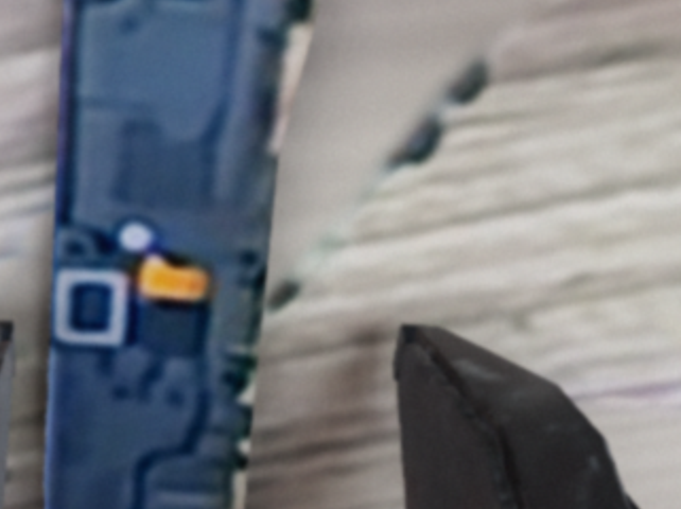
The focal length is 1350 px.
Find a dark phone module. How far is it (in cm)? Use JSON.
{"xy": [202, 39], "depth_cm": 11.1}
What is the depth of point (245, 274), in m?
0.123
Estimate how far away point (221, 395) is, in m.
0.130
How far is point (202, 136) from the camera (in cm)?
11.6
